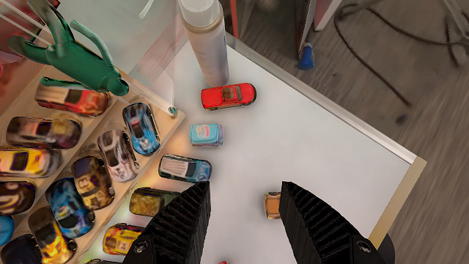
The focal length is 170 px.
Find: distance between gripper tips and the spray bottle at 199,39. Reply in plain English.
Around 12.7 cm to the spray bottle at 199,39.
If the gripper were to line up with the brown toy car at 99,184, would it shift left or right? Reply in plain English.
left
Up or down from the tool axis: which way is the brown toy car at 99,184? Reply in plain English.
The gripper should go down.
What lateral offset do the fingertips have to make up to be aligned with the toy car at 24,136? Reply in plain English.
Best guess: 20.7 cm to the left.
